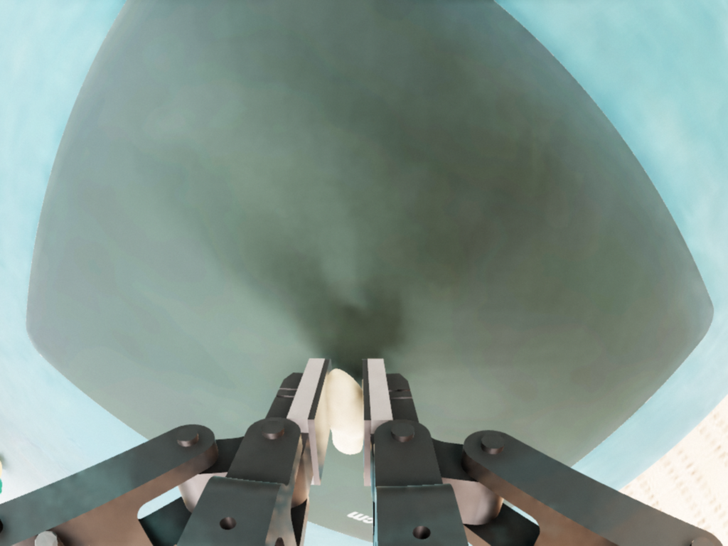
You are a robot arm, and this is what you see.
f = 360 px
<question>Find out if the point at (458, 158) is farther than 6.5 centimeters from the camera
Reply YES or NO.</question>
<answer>YES</answer>
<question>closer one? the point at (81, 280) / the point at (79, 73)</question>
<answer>The point at (79, 73)</answer>
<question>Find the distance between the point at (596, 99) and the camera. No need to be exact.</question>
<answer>Approximately 9 centimeters</answer>
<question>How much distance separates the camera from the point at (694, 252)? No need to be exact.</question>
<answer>Approximately 11 centimeters</answer>
